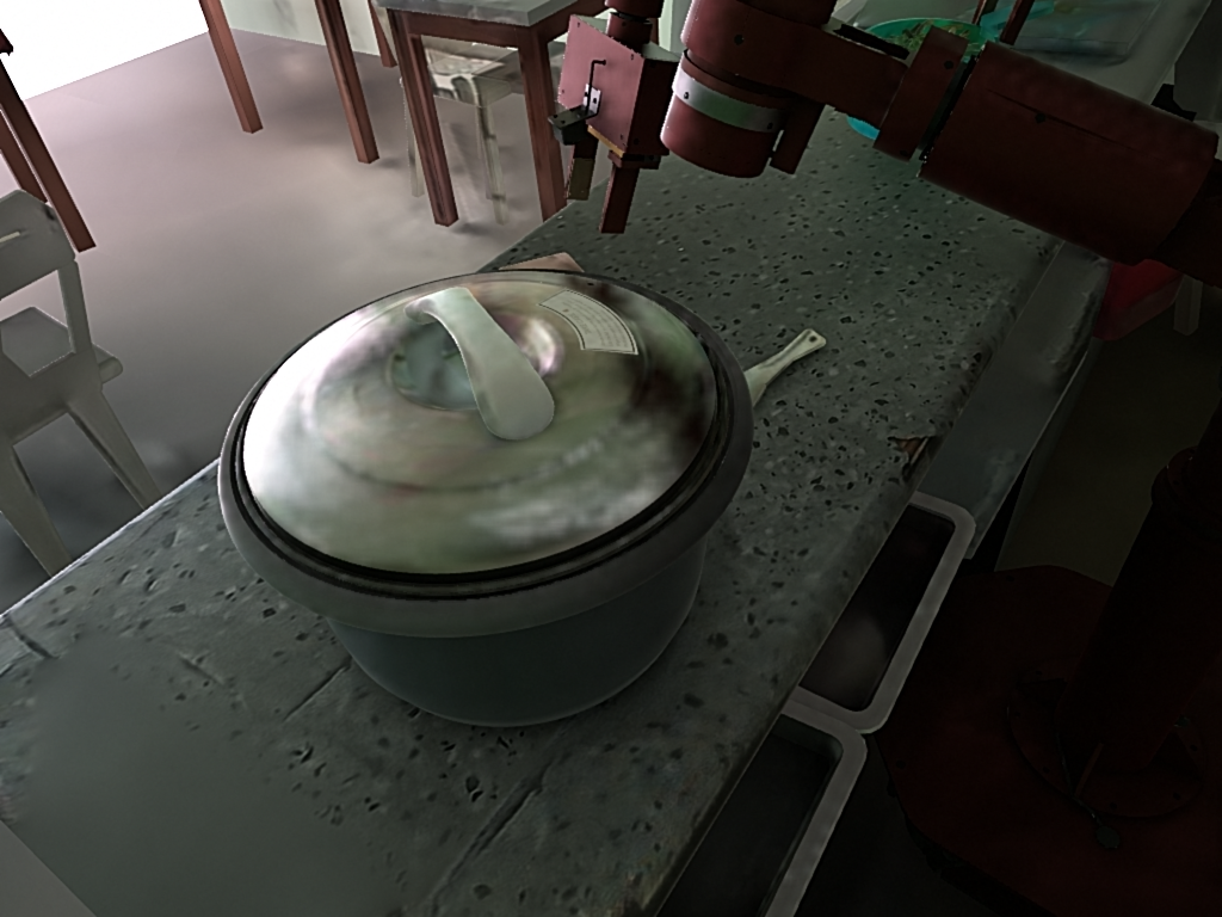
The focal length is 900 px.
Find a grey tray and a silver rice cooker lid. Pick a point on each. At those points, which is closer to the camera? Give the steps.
Grey tray: at (934, 596), depth ≈ 99.0 cm
Silver rice cooker lid: at (365, 481), depth ≈ 45.5 cm
Depths: 45.5 < 99.0
Closer: silver rice cooker lid
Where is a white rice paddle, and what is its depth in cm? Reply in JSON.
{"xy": [802, 344], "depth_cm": 81.6}
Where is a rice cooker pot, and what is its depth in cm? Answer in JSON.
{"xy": [611, 611], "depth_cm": 48.6}
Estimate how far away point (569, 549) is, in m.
0.434
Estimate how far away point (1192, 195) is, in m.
0.427
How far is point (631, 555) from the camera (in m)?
0.434
